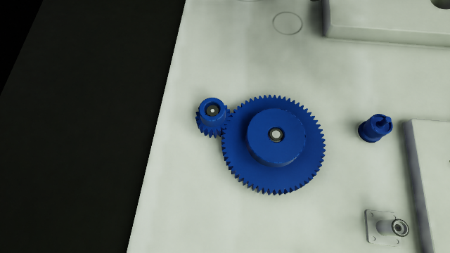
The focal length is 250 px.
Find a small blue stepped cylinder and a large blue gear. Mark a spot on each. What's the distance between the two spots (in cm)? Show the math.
Small blue stepped cylinder: at (377, 127), depth ≈ 15.1 cm
Large blue gear: at (256, 171), depth ≈ 14.6 cm
Difference across the image ≈ 7.6 cm
Depth difference = 15.1 - 14.6 = 0.5 cm
Distance = sqrt(difference across the image^2 + depth difference^2) = sqrt(7.6^2 + 0.5^2) = 7.6 cm
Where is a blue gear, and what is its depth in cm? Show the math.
Pixel: (207, 128)
Edge pixels: (198, 110), (225, 125)
Span in the image = sqrt((225 - 198)^2 + (125 - 110)^2) = 31 px
Physical span ≈ 2.0 cm
Depth = focal length * physical span / span in the image = 250 * 2.0 / 31 = 16.1 cm
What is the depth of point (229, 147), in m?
0.15
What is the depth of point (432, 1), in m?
0.20
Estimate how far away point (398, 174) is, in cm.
15.3
